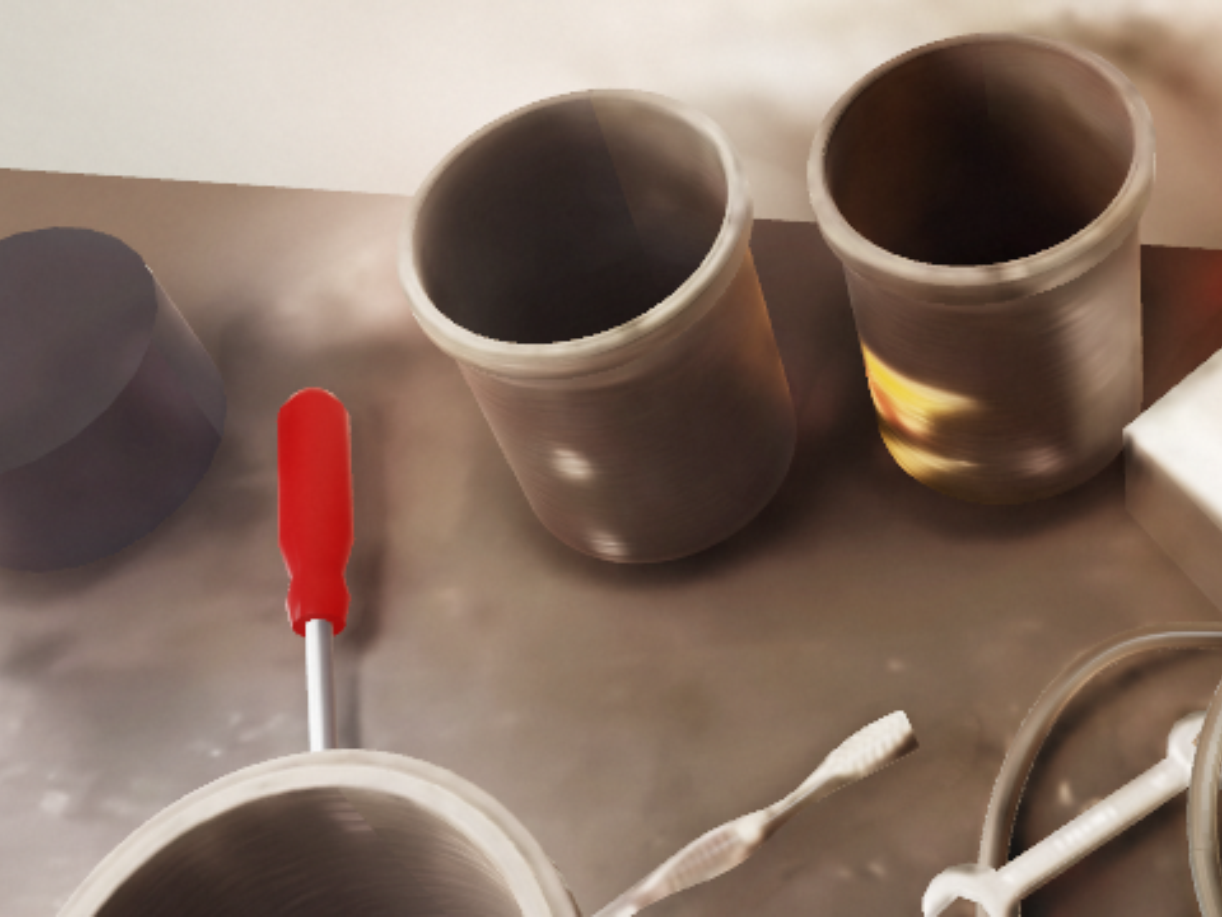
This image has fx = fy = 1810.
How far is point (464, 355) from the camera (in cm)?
52.7
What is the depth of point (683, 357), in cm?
53.7
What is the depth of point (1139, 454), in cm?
54.8
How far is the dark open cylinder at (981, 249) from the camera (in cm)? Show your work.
Real size ≈ 14.9 cm
Edge pixels: (981, 33), (981, 503)
Size in the image = 503 − 33 = 470 px
Distance from the camera = focal length × real size / size in the image = 1810 × 14.9 / 470 = 57.4 cm
